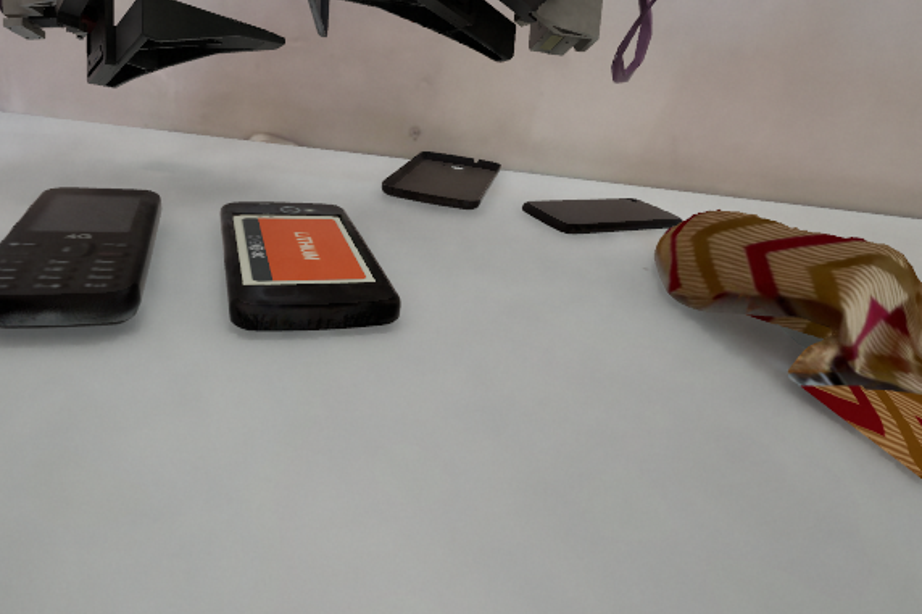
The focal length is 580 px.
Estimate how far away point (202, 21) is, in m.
0.300
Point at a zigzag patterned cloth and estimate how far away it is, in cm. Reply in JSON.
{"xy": [808, 295], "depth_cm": 22.5}
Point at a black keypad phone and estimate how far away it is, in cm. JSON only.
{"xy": [42, 258], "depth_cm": 21.7}
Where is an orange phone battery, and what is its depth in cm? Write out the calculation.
Position in the image: (269, 242)
Edges: (238, 249), (357, 249)
Apparent span = 357 - 238 = 119 px
Physical span ≈ 5.4 cm
Depth = focal length * physical span / apparent span = 580 * 5.4 / 119 = 26.3 cm
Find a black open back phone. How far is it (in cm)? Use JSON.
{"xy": [328, 308], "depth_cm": 22.1}
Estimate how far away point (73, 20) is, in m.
0.334
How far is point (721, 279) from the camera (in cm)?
26.2
